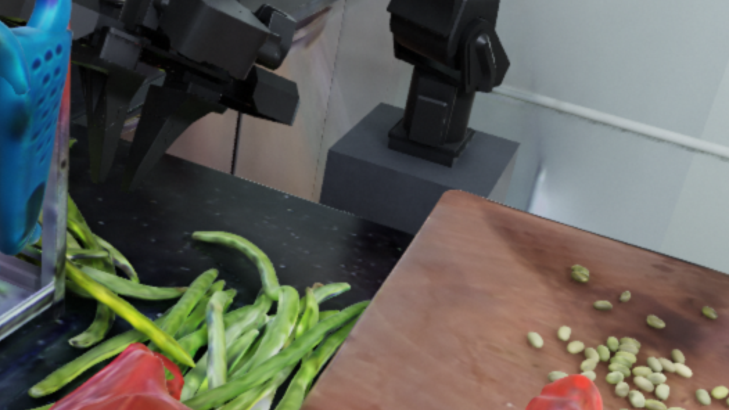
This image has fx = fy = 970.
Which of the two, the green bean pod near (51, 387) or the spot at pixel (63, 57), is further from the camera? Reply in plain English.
Looking at the green bean pod near (51, 387) and the spot at pixel (63, 57), the one further back is the green bean pod near (51, 387).
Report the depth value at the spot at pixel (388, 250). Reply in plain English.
The spot at pixel (388, 250) is at a depth of 680 millimetres.
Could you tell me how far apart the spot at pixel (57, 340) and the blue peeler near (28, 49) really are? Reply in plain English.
The estimated distance from the blue peeler near (28, 49) to the spot at pixel (57, 340) is 201 millimetres.
